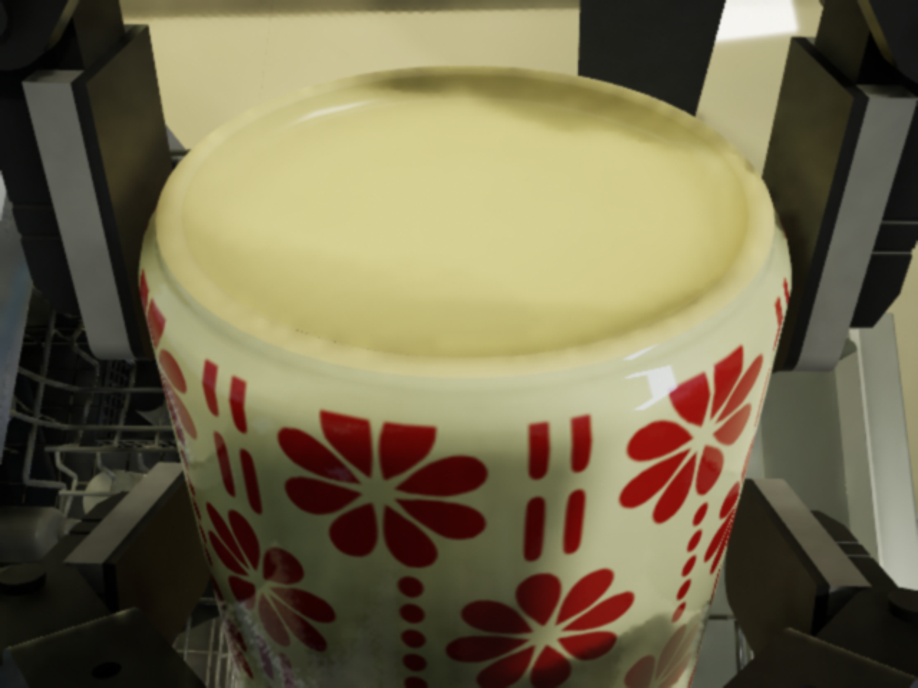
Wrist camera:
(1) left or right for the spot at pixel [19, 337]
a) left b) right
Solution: a)
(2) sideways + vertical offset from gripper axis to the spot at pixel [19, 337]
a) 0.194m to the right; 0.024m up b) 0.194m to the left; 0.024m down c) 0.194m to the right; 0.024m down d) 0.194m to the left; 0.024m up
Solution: b)
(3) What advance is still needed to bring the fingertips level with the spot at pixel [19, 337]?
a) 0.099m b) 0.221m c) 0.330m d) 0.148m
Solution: b)
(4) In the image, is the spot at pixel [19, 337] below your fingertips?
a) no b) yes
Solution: a)
